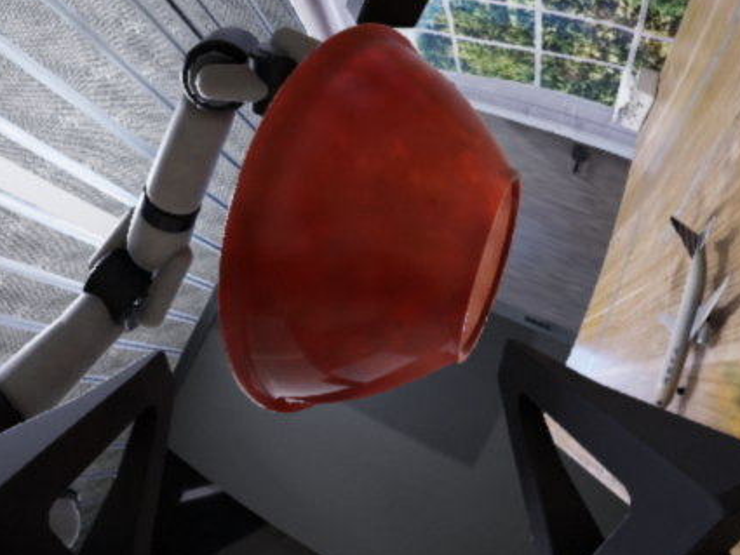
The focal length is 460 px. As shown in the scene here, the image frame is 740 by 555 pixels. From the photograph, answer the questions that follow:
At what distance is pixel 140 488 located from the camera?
0.090 meters

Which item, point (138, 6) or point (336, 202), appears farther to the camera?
point (138, 6)

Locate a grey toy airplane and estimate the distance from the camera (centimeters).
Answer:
(683, 326), 27.5 centimeters

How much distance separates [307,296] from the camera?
0.123 meters

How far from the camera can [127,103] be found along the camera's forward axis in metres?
1.405

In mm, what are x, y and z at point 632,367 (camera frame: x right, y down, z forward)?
(271, 96, 414)

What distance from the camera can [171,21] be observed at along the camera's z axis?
1400mm

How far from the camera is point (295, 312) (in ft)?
0.410

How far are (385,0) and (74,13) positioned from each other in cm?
140.6

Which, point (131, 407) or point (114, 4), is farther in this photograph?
point (114, 4)

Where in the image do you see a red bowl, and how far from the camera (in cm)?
[316,216], 11.7 cm

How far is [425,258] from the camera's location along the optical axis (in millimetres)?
127

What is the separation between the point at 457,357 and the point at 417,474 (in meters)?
1.934

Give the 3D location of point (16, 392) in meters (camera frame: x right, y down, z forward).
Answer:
(-0.354, 0.126, 0.357)

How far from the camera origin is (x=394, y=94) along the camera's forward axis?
0.127m

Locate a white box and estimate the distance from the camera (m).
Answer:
[648,80], 0.737 m

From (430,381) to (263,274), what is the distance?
1.948m

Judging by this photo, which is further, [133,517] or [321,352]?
[321,352]

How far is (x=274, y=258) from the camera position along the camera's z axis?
11.9 cm

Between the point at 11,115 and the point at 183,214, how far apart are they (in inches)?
45.17
